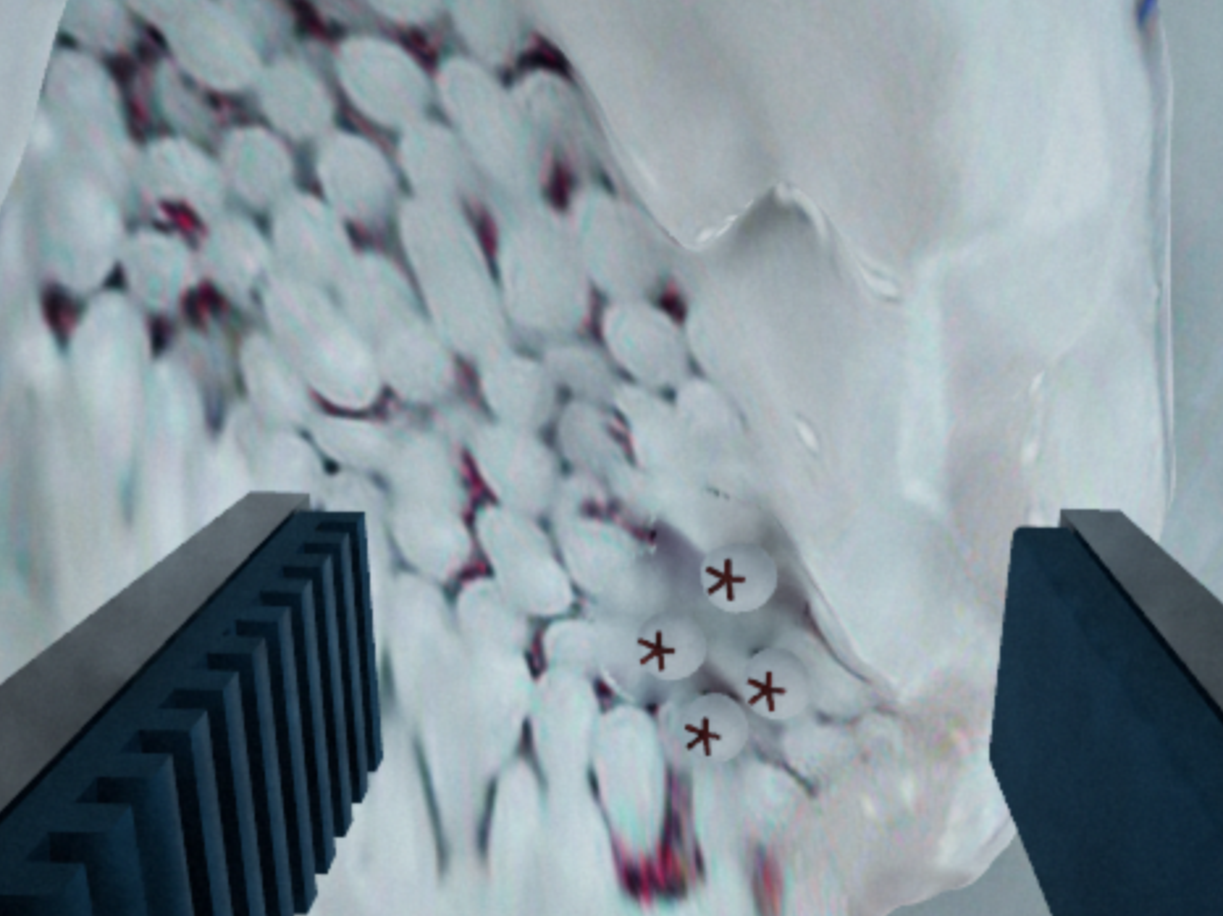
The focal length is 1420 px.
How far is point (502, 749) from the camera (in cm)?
29.4
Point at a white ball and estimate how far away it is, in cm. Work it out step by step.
Position in the image: (770, 667)
Edge pixels: (776, 648), (776, 719)
Span in pixels = 719 - 648 = 71 px
Real span ≈ 1.4 cm
Distance = focal length · real span / span in pixels = 1420 · 1.4 / 71 = 28.0 cm
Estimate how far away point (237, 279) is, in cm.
28.5
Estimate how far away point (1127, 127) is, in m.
0.220
